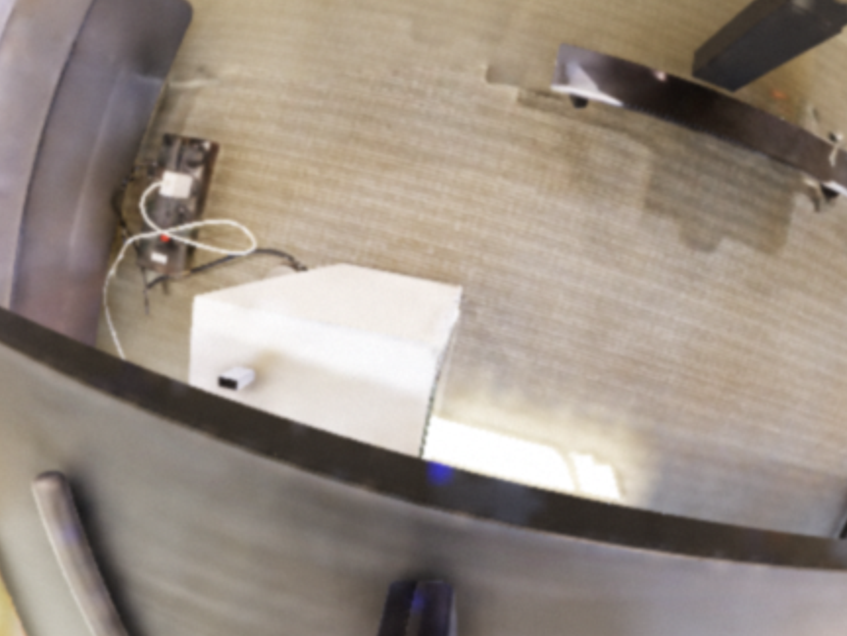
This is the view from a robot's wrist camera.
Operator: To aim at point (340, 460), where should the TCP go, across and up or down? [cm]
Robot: left: 1.5, up: 2.9
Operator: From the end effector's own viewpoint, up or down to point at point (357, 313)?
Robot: up
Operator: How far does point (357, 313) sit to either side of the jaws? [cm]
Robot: left: 9.6
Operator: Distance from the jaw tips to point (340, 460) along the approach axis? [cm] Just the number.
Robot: 0.7
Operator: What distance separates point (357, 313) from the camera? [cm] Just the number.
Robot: 40.0
